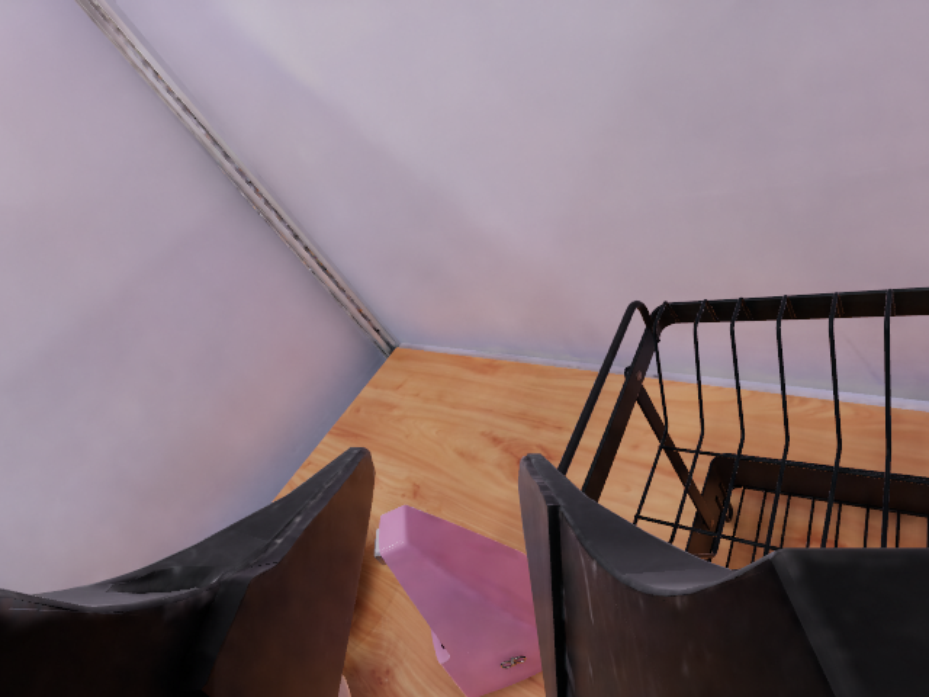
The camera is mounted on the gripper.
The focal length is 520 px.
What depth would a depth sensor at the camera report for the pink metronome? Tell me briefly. Close to 411 mm.
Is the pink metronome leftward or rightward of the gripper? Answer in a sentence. I'd say right.
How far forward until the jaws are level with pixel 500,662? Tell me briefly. 45 mm.
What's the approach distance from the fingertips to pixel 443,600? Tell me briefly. Roughly 69 mm.
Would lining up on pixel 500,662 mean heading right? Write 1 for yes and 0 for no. 1
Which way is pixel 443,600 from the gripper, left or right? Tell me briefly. Looks like left.
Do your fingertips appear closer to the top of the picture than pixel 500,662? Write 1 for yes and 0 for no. 1.
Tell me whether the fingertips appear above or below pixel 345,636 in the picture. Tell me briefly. In the picture, the fingertips are above pixel 345,636.
